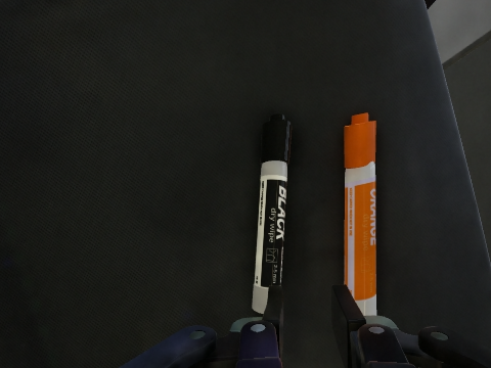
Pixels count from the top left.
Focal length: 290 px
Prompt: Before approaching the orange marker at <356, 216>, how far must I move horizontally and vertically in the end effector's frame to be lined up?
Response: Shift 33 millimeters right and 40 millimeters up.

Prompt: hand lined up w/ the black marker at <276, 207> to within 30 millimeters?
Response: No.

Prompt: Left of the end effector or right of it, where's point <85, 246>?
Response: Going by the photo, left.

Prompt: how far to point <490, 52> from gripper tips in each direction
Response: 225 millimeters right, 208 millimeters up and 194 millimeters forward.

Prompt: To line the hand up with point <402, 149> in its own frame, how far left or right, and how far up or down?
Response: Move the gripper 65 millimeters right and 82 millimeters up.

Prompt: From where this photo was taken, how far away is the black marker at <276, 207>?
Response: 169 millimeters or so.

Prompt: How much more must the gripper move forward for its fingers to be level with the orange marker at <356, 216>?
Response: About 35 millimeters, forward only.

